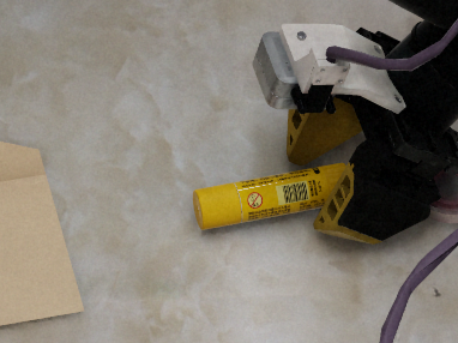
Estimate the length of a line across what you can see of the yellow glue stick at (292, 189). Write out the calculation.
Actual size ≈ 2.5 cm
Opposite edges: (289, 171), (296, 212)
Size in pixels = sqrt((296 - 289)^2 + (212 - 171)^2) = 42 px
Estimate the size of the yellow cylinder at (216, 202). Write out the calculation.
Actual size ≈ 2.5 cm
Opposite edges: (213, 185), (221, 226)
Size in pixels = sqrt((221 - 213)^2 + (226 - 185)^2) = 42 px
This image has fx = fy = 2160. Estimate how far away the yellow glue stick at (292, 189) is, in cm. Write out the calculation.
Depth = focal length * actual size / size in pixels = 2160 * 2.5 / 42 = 128.6 cm
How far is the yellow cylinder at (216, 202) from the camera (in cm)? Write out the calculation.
Depth = focal length * actual size / size in pixels = 2160 * 2.5 / 42 = 128.6 cm
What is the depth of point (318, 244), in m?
1.335
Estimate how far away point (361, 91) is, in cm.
124.7
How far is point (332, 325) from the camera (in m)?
1.302
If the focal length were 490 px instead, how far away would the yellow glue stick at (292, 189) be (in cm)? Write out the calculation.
Depth = focal length * actual size / size in pixels = 490 * 2.5 / 42 = 29.2 cm
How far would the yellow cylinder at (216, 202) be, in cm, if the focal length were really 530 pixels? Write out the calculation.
Depth = focal length * actual size / size in pixels = 530 * 2.5 / 42 = 31.5 cm
